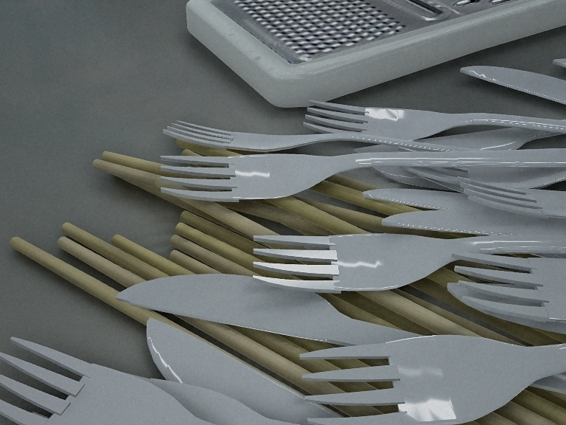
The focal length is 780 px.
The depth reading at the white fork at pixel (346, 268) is 24.9cm.
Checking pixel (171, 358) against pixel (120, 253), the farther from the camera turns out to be pixel (120, 253).
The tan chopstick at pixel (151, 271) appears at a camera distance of 26.3cm.
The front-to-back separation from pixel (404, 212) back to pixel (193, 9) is 13.1cm.
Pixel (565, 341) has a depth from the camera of 22.8cm.
